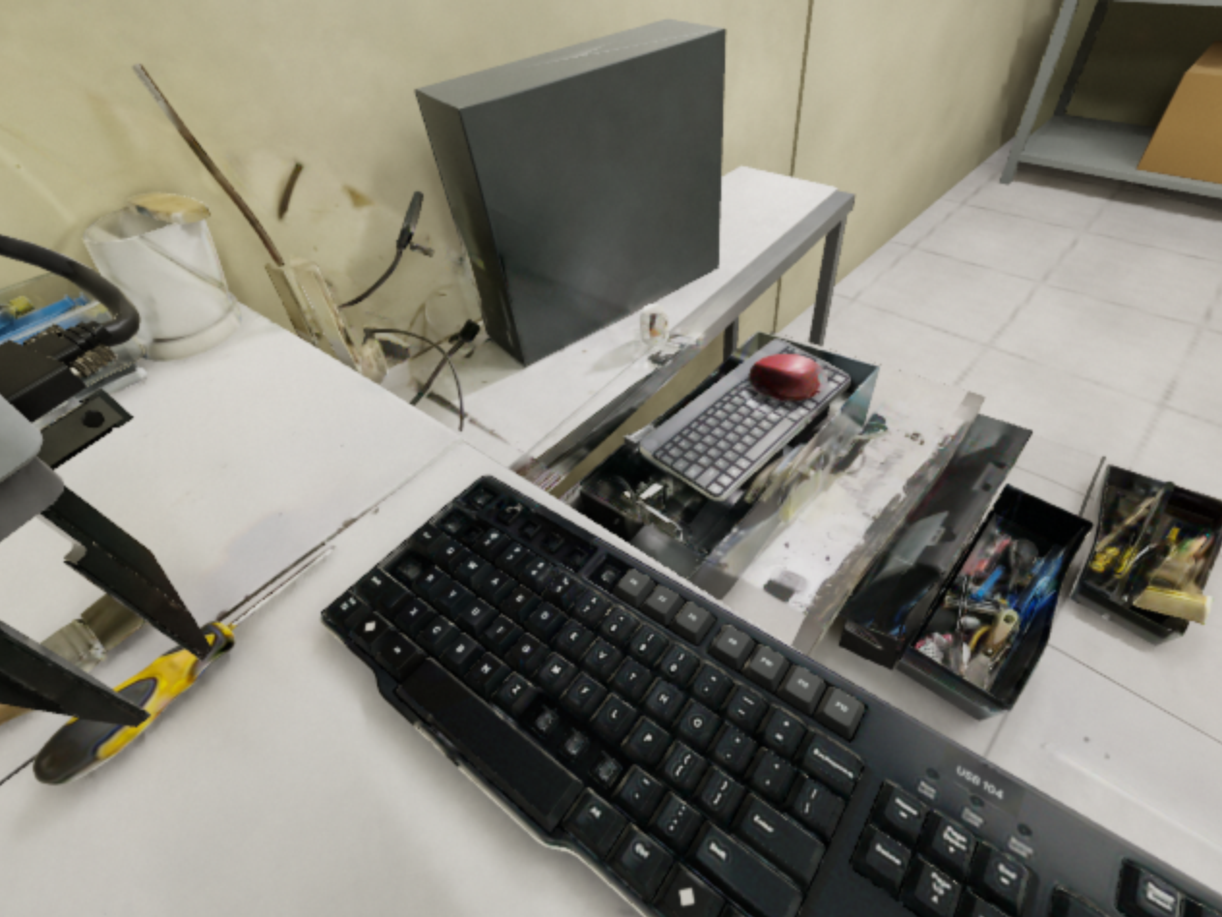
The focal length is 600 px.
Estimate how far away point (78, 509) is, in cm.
18.6
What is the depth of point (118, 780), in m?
0.301
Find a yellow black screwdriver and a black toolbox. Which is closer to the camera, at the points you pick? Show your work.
Yellow black screwdriver: pixel (49, 765), depth ≈ 28.4 cm
Black toolbox: pixel (952, 685), depth ≈ 91.6 cm
Compare the depths: 28.4 < 91.6
Closer: yellow black screwdriver
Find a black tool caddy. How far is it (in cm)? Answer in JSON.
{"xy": [1128, 490], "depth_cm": 120.3}
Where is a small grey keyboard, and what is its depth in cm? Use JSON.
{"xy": [749, 426], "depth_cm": 74.7}
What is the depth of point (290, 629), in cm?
35.3
